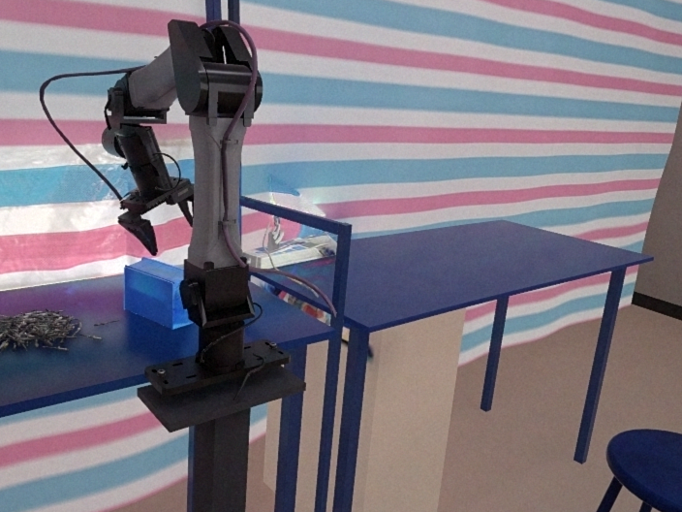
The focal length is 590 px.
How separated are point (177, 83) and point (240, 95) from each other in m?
0.082

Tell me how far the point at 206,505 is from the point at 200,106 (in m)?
0.552

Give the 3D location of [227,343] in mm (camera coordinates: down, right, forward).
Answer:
(115, -153, 782)

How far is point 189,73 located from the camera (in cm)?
70.2

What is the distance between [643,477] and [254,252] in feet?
3.090

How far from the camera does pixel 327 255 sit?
157.1 centimetres

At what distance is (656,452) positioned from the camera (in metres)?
1.327

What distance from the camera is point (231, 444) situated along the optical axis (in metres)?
0.819

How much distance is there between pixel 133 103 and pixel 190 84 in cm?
21.6

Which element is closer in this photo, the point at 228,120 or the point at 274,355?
the point at 228,120

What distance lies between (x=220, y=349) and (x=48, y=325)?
0.337 m

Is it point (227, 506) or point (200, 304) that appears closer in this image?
point (200, 304)

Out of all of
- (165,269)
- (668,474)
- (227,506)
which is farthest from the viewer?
(668,474)

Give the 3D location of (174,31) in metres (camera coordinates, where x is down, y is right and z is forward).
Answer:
(-0.281, -0.209, 0.718)

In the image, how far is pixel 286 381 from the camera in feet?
2.784

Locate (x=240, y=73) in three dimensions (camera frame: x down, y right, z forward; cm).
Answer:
(-22.9, -12.7, 72.7)

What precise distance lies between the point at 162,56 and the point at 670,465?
1252mm

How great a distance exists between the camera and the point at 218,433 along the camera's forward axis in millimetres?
800

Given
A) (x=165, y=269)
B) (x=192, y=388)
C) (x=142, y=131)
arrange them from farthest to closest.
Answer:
(x=165, y=269) → (x=142, y=131) → (x=192, y=388)

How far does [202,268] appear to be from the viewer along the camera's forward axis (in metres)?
0.760

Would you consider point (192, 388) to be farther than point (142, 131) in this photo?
No

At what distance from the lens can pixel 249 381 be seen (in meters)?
0.838

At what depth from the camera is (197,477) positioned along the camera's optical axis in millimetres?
855
